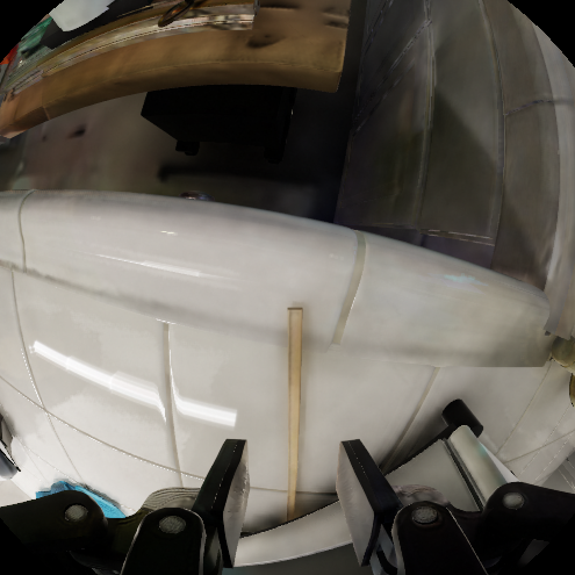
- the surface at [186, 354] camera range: 9 centimeters
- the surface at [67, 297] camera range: 8 centimeters
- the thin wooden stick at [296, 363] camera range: 8 centimeters
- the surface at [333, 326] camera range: 8 centimeters
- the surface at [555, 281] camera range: 8 centimeters
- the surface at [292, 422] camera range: 9 centimeters
